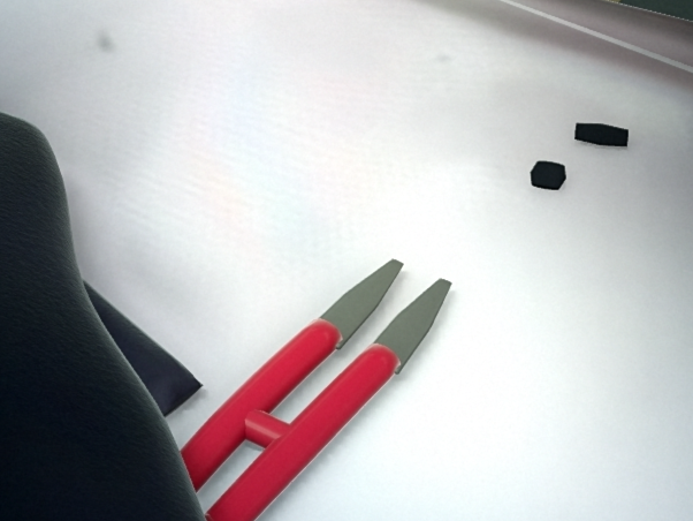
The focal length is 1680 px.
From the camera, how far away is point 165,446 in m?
0.375

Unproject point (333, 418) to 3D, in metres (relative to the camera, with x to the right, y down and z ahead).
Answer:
(-0.003, 0.039, 0.417)

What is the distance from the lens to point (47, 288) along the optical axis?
401 mm

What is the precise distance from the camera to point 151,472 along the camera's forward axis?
363 millimetres

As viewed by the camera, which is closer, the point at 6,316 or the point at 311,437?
the point at 6,316

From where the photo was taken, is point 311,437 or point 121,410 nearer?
point 121,410

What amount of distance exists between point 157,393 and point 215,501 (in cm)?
3.7

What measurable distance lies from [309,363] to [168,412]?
1.51 inches

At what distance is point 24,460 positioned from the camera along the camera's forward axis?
1.137ft

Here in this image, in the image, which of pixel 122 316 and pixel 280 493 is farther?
pixel 122 316

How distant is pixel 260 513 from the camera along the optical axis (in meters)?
0.397

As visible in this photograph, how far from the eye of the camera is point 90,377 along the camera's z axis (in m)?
0.380

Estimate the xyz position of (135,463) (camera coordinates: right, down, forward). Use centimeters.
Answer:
(-4.6, 4.4, 36.3)

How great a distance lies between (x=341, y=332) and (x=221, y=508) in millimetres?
70

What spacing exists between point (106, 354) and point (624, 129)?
8.04 inches

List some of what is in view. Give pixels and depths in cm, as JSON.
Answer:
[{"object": "red thread snips", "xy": [254, 407], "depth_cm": 41.8}, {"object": "black scrap", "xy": [614, 135], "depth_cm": 52.1}]

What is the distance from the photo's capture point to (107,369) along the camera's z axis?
38.6cm

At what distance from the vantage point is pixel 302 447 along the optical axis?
408mm
